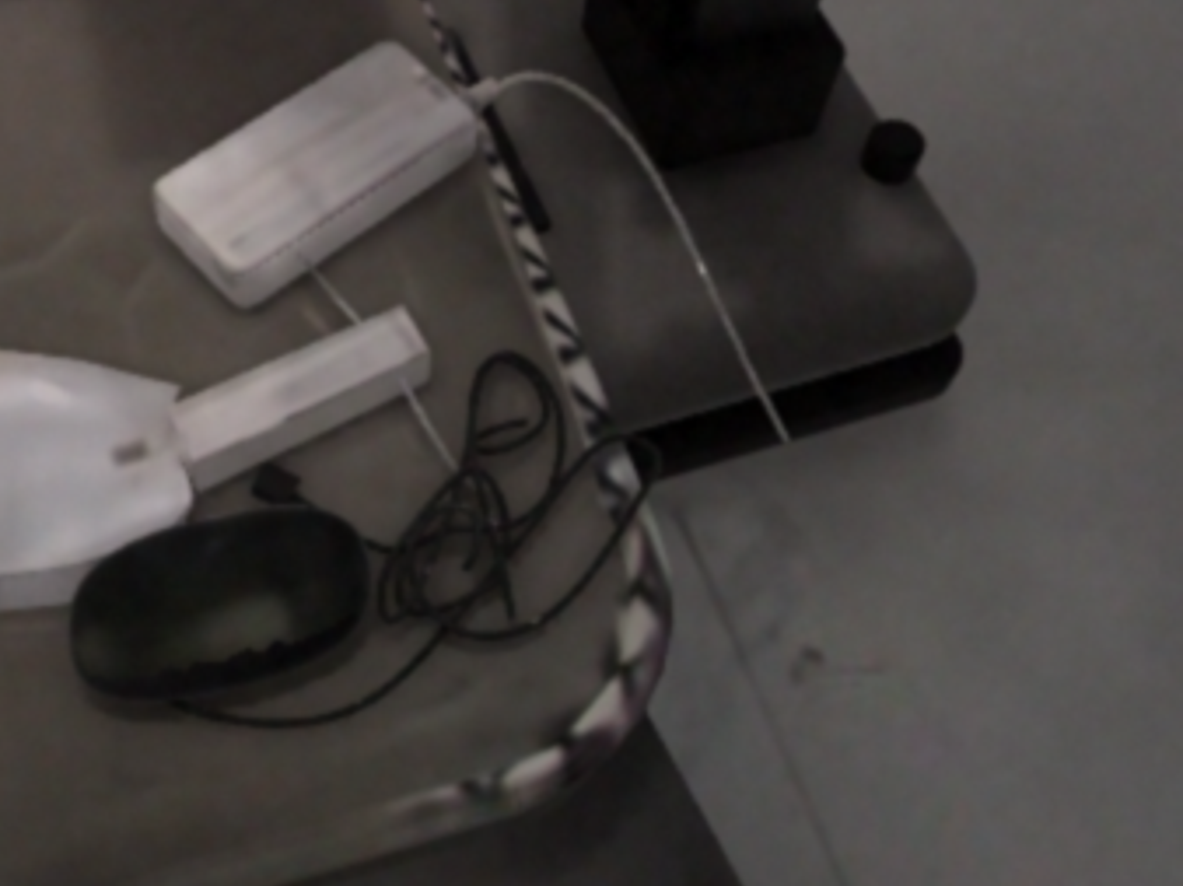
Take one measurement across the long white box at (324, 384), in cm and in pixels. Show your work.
Physical size ~ 11.4 cm
Opposite edges: (178, 451), (423, 339)
Size in pixels = sqrt((423 - 178)**2 + (451 - 339)**2) = 269 px
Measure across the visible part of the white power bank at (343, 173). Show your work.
Physical size ~ 7.4 cm
Opposite edges: (291, 98), (377, 223)
Size in pixels = sqrt((377 - 291)**2 + (223 - 98)**2) = 152 px
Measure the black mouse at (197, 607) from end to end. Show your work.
Physical size ~ 11.8 cm
Opposite edges: (66, 638), (370, 568)
Size in pixels = sqrt((370 - 66)**2 + (638 - 568)**2) = 312 px
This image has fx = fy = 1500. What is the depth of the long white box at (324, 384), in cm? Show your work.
Depth = focal length * physical size / size in pixels = 1500 * 11.4 / 269 = 63.6 cm
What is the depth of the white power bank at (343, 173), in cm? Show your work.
Depth = focal length * physical size / size in pixels = 1500 * 7.4 / 152 = 73.0 cm
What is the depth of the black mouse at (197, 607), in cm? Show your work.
Depth = focal length * physical size / size in pixels = 1500 * 11.8 / 312 = 56.7 cm
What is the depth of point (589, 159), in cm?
107.2
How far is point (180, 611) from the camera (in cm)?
55.3
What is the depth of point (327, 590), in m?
0.566
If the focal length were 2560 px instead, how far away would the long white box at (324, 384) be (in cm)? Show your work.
Depth = focal length * physical size / size in pixels = 2560 * 11.4 / 269 = 108.5 cm
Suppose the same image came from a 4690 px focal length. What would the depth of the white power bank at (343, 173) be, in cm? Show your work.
Depth = focal length * physical size / size in pixels = 4690 * 7.4 / 152 = 228.3 cm
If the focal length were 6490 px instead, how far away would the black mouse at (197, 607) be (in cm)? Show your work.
Depth = focal length * physical size / size in pixels = 6490 * 11.8 / 312 = 245.5 cm
